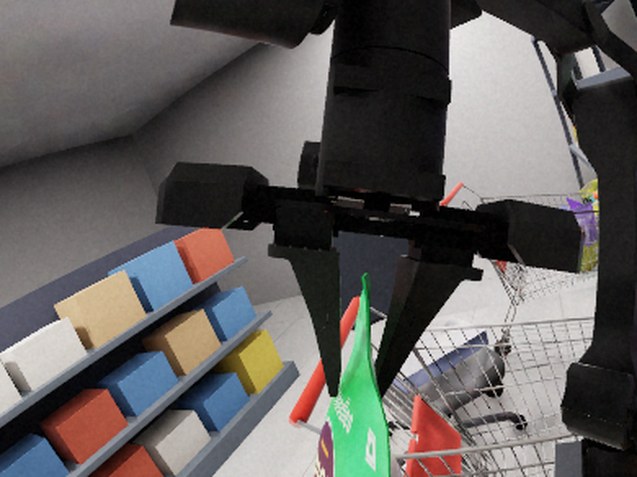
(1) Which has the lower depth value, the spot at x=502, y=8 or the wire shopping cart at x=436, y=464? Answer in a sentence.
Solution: The nearer to the camera, of the spot at x=502, y=8 and the wire shopping cart at x=436, y=464, is the spot at x=502, y=8.
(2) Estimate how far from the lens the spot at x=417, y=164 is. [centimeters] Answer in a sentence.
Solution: By my estimate, the spot at x=417, y=164 is 16.3 centimeters from the camera.
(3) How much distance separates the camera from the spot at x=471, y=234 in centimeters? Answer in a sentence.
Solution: From where the picture was taken, the spot at x=471, y=234 is about 18.3 centimeters away.
